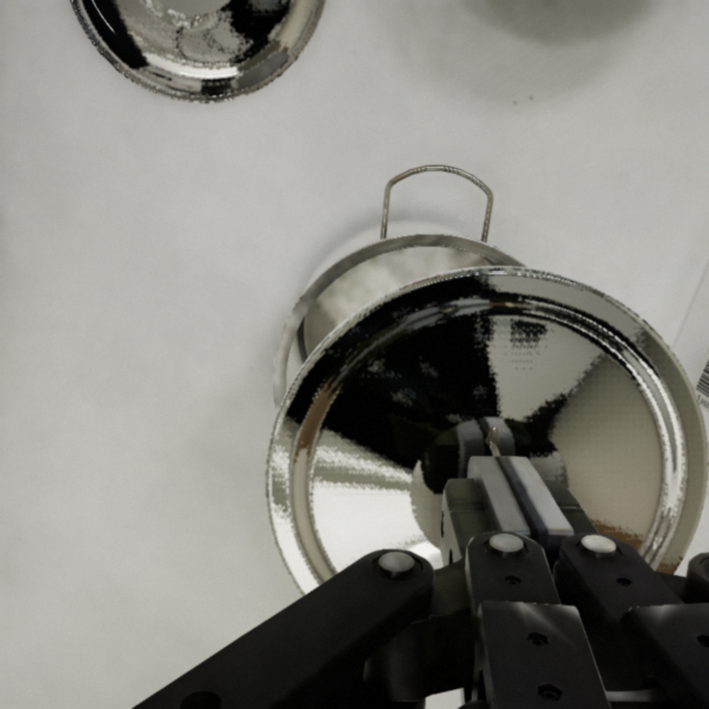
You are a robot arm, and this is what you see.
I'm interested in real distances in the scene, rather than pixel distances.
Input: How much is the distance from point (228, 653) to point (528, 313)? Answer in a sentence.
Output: The distance from point (228, 653) to point (528, 313) is 9.8 cm.
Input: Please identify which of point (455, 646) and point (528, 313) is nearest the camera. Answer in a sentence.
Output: For point (455, 646) versus point (528, 313), closer to the camera is point (455, 646).
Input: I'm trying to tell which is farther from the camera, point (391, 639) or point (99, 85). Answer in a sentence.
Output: As for point (391, 639) and point (99, 85), the farther away is point (99, 85).
